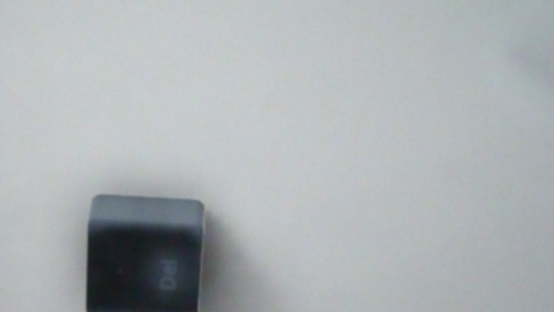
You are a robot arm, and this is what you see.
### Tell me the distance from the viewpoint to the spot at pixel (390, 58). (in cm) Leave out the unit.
15.6

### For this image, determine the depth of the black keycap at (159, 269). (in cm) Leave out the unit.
15.6

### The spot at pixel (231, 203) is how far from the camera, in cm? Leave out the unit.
16.3

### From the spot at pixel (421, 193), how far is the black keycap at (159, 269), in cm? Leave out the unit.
3.8

